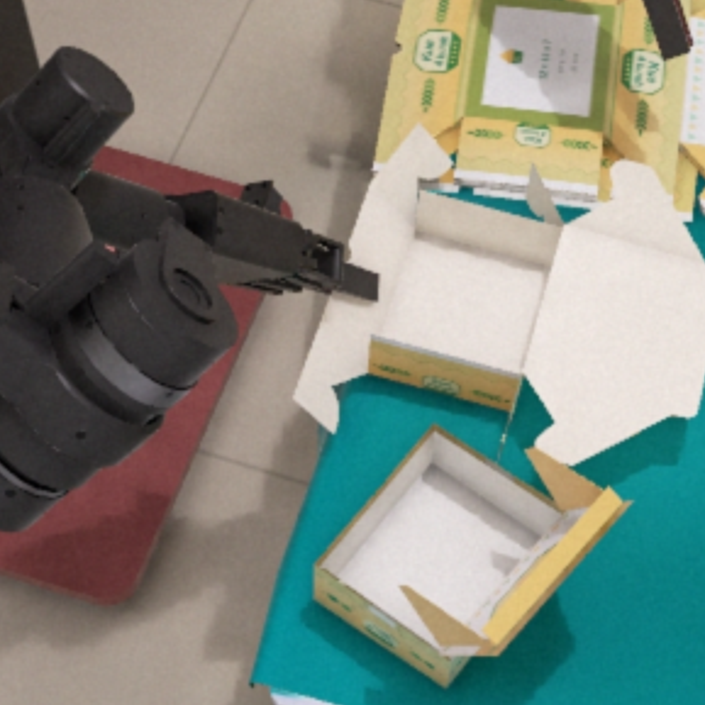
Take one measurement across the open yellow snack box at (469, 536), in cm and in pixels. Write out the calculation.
Actual size ≈ 19.0 cm
Edges: (379, 643), (542, 451)
Apparent size = √((542 - 379)² + (643 - 451)²) = 252 px
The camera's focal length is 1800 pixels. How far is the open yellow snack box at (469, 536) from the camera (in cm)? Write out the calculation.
Depth = focal length · actual size / apparent size = 1800 · 19.0 / 252 = 135.7 cm
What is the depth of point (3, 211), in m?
0.997
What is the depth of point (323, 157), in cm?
196.0
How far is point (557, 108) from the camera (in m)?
1.574
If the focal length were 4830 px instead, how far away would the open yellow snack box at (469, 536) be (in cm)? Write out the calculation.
Depth = focal length · actual size / apparent size = 4830 · 19.0 / 252 = 364.2 cm
